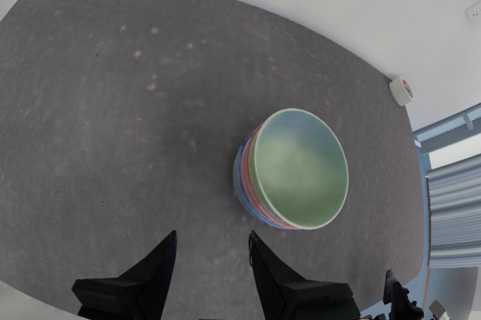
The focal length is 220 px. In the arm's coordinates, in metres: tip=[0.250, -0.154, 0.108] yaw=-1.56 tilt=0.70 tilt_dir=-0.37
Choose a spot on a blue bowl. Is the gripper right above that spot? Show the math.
Blue bowl: pixel (236, 181)
Going straight down, the gripper lands at: (182, 227)
Offset right in the picture: about 0.057 m
Offset up in the picture: about 0.059 m
Picture right, in the arm's axes = (cos(yaw), sin(yaw)) = (cos(-1.56), sin(-1.56)) = (0.011, -1.000)
Picture up, in the arm's axes = (-sin(yaw), cos(yaw)) = (1.000, 0.011)
Move = offset right * picture right + offset up * picture up = 0.057 * (0.011, -1.000) + 0.059 * (1.000, 0.011) = (0.060, -0.056) m
New position = tip + move = (0.250, -0.154) + (0.060, -0.056) = (0.310, -0.210) m
Length of the move = sqrt(0.060^2 + (-0.056)^2) = 0.082 m
Lined up (within 0.02 m)? 0.082 >= 0.02, so no
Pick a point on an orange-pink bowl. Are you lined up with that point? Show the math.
Orange-pink bowl: pixel (244, 180)
Going straight down, the gripper lands at: (182, 227)
Offset right in the picture: about 0.057 m
Offset up in the picture: about 0.056 m
Picture right, in the arm's axes = (cos(yaw), sin(yaw)) = (cos(-1.56), sin(-1.56)) = (0.011, -1.000)
Picture up, in the arm's axes = (-sin(yaw), cos(yaw)) = (1.000, 0.011)
Move = offset right * picture right + offset up * picture up = 0.057 * (0.011, -1.000) + 0.056 * (1.000, 0.011) = (0.057, -0.056) m
New position = tip + move = (0.250, -0.154) + (0.057, -0.056) = (0.307, -0.210) m
Length of the move = sqrt(0.057^2 + (-0.056)^2) = 0.080 m
Lined up (within 0.02 m)? 0.080 >= 0.02, so no
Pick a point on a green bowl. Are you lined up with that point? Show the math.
Green bowl: pixel (317, 167)
Going straight down, the gripper lands at: (182, 227)
Offset right in the picture: about 0.184 m
Offset up in the picture: about 0.084 m
Picture right, in the arm's axes = (cos(yaw), sin(yaw)) = (cos(-1.56), sin(-1.56)) = (0.011, -1.000)
Picture up, in the arm's axes = (-sin(yaw), cos(yaw)) = (1.000, 0.011)
Move = offset right * picture right + offset up * picture up = 0.184 * (0.011, -1.000) + 0.084 * (1.000, 0.011) = (0.086, -0.183) m
New position = tip + move = (0.250, -0.154) + (0.086, -0.183) = (0.336, -0.337) m
Length of the move = sqrt(0.086^2 + (-0.183)^2) = 0.202 m
Lined up (within 0.02 m)? 0.202 >= 0.02, so no
